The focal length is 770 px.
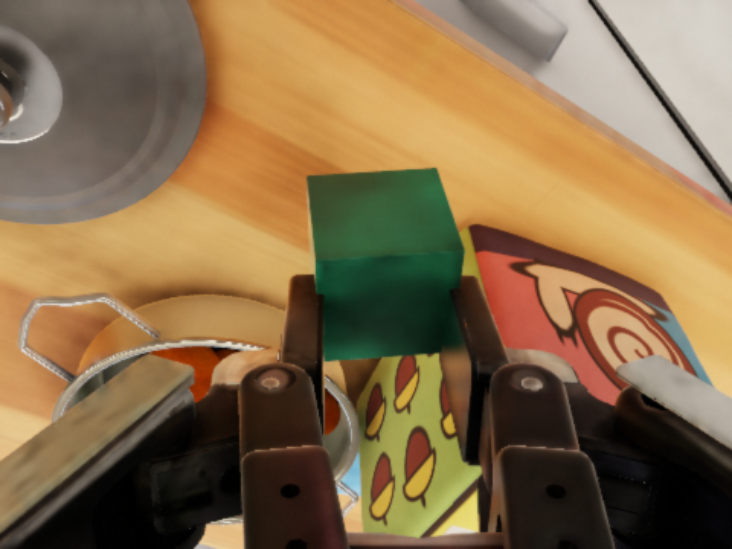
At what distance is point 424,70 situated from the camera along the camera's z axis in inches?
7.81

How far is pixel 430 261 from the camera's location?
0.152 m

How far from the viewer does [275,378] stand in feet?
0.398

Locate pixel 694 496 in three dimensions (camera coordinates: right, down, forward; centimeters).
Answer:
(4.9, 3.3, 11.8)

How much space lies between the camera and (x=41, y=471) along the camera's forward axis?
9.6 centimetres

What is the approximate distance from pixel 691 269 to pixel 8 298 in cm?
21.8

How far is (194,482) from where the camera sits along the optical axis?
0.385ft

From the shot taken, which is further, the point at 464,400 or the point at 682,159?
the point at 682,159

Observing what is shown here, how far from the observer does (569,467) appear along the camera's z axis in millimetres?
100

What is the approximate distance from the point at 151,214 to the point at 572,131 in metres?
0.121

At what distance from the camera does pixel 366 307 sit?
158mm

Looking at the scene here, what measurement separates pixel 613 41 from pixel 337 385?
1.062ft

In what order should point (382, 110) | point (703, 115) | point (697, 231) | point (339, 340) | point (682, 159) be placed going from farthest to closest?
point (703, 115) → point (682, 159) → point (697, 231) → point (382, 110) → point (339, 340)

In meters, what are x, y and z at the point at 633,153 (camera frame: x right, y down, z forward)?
(0.076, -0.034, 0.223)

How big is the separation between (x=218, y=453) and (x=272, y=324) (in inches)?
4.73

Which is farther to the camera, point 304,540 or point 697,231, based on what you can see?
point 697,231

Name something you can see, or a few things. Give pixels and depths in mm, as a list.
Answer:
- green block (385,243): 152 mm

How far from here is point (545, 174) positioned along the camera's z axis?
223mm
